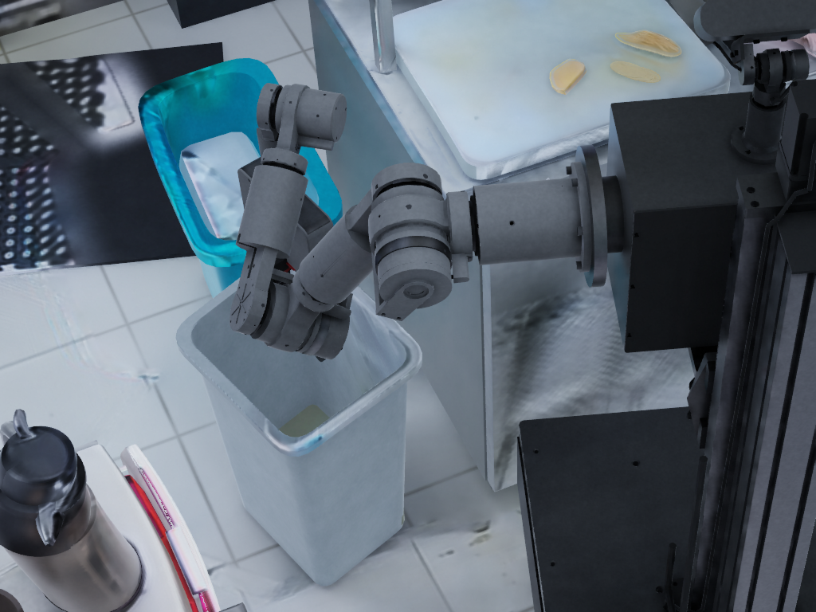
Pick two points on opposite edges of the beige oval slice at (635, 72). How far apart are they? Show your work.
Actual size ≈ 7.3 cm
Opposite edges: (610, 64), (659, 80)
Size in the image = sqrt((659 - 610)^2 + (80 - 64)^2) = 52 px
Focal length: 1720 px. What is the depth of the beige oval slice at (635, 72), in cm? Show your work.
Distance from the camera = focal length * actual size / size in the image = 1720 * 7.3 / 52 = 241.5 cm
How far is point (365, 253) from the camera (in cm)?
208.3
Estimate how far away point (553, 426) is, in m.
2.58
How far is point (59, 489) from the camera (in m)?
1.85
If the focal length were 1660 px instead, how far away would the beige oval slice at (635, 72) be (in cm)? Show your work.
Distance from the camera = focal length * actual size / size in the image = 1660 * 7.3 / 52 = 233.0 cm
